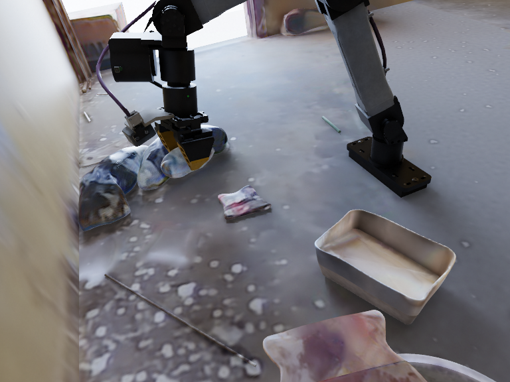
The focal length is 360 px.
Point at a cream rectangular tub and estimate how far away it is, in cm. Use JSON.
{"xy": [403, 286], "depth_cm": 50.3}
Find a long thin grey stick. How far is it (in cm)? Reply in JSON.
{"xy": [212, 339], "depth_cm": 51.4}
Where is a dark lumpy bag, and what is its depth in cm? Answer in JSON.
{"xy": [105, 184], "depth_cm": 76.2}
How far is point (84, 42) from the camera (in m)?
1.573
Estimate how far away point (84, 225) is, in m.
0.715
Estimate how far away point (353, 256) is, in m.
0.546
